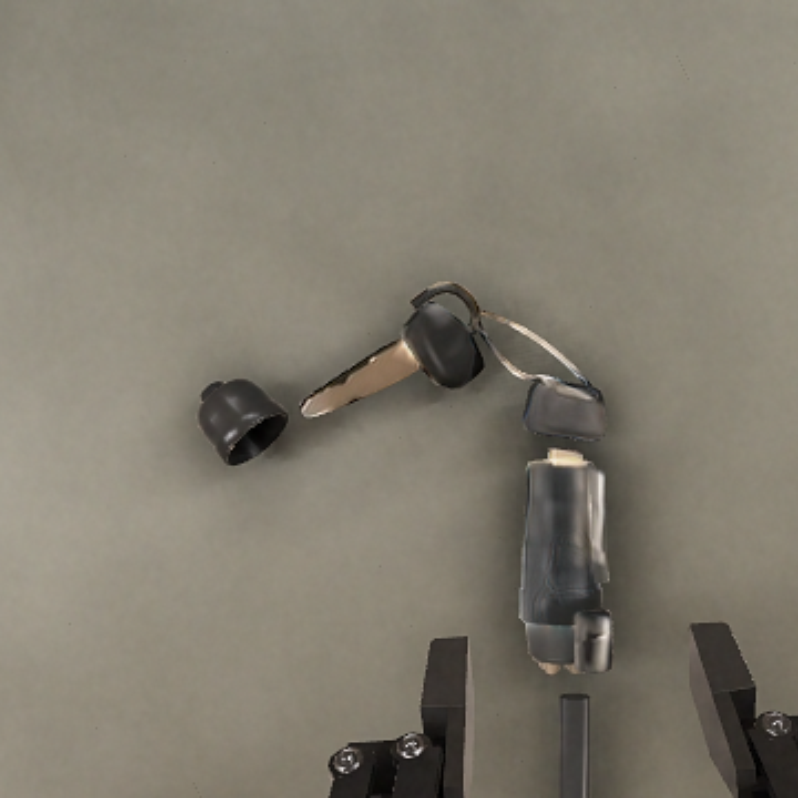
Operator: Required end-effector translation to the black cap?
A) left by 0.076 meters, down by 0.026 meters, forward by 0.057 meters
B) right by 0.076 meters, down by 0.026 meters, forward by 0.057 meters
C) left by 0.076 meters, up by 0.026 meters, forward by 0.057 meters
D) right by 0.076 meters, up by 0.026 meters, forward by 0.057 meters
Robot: C
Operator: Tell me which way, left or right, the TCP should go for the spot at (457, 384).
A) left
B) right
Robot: A
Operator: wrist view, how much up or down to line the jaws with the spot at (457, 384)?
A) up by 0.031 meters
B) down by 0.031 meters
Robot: A
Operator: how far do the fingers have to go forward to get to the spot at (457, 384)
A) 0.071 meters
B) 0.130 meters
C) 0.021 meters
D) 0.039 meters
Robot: A
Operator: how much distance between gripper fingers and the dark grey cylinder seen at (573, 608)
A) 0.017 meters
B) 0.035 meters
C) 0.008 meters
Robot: B
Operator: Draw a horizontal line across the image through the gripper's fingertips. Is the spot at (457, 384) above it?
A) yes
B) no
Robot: A
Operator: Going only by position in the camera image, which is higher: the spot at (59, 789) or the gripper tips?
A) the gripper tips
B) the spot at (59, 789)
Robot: A
